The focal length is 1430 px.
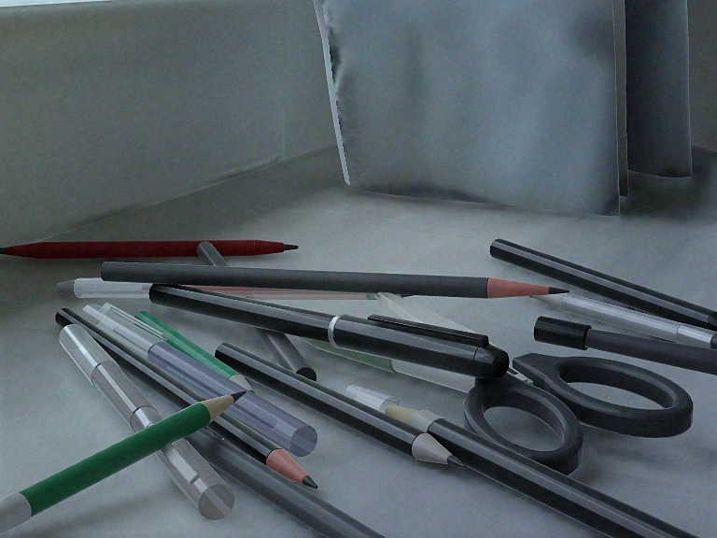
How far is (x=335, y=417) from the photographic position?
41.9 cm

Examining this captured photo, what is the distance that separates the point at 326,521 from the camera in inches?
13.34

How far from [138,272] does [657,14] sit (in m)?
0.429

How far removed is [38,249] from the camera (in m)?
0.599

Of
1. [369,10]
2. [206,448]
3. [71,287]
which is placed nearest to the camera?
[206,448]

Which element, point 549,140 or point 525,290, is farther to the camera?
point 549,140

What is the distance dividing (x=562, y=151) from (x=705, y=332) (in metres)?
0.239

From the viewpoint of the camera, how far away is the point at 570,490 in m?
0.357

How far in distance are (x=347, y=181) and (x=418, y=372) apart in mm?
348

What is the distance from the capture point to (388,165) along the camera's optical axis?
0.765m

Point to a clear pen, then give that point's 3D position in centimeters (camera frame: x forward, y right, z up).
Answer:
(113, 391), at (41.8, -7.2, -3.6)

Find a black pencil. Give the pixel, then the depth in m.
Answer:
(267, 377), 0.444 m

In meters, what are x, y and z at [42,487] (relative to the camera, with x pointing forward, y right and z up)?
(0.339, -0.075, -0.052)

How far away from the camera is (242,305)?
490mm

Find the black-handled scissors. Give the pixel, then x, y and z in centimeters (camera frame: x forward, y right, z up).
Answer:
[526, 377], at (43.0, 5.1, -3.3)

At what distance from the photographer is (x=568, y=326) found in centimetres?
27.8

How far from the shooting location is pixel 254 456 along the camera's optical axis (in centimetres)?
38.5

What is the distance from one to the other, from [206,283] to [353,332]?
0.082m

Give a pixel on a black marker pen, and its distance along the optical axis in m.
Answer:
[243,315], 0.489 m

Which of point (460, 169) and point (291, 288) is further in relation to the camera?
point (460, 169)

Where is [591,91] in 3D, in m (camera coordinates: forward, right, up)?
(0.715, 0.117, 0.089)
